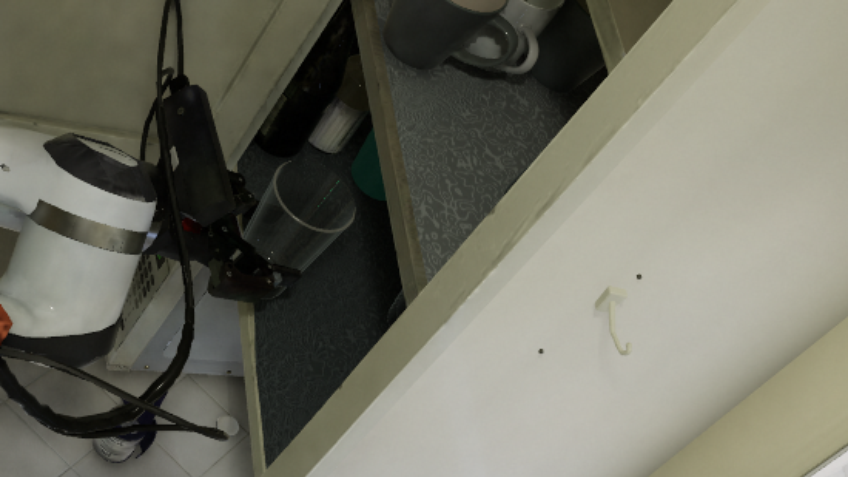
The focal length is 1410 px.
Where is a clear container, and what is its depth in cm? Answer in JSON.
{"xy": [315, 198], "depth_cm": 139.8}
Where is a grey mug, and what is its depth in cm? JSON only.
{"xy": [409, 22], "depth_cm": 127.6}
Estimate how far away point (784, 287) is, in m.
1.11
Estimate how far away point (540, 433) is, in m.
1.23
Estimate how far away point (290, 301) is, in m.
1.49
